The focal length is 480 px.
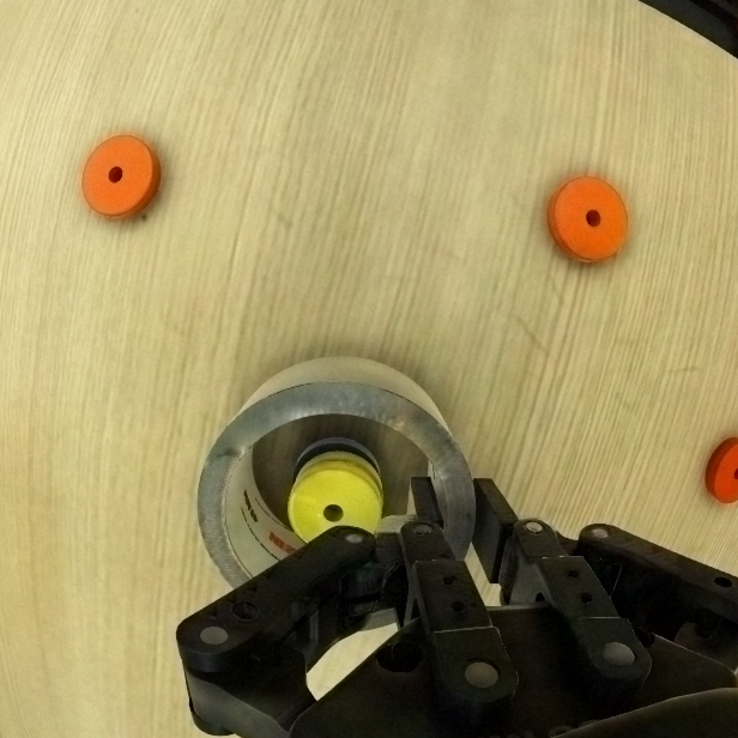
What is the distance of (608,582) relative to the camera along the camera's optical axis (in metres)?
0.118

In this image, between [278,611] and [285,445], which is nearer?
[278,611]

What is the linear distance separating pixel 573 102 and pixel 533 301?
9.6 centimetres

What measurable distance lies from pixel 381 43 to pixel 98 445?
0.227m

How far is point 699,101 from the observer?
179 millimetres

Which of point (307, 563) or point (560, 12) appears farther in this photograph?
point (560, 12)

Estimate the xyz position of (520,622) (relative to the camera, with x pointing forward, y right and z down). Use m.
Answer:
(0.085, 0.031, 0.052)

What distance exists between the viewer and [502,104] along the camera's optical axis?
0.180 metres

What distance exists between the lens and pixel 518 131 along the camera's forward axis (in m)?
0.183

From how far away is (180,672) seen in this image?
8.91 inches

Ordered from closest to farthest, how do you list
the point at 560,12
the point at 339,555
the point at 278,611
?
the point at 278,611, the point at 339,555, the point at 560,12

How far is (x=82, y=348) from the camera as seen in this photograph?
19.4 centimetres

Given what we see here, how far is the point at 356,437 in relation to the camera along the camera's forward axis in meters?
0.203

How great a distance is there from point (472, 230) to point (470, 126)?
0.152ft

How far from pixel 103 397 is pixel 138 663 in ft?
0.550

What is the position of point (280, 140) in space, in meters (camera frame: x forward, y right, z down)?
(0.182, -0.036, -0.096)

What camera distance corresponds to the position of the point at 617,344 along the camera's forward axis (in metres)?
0.199
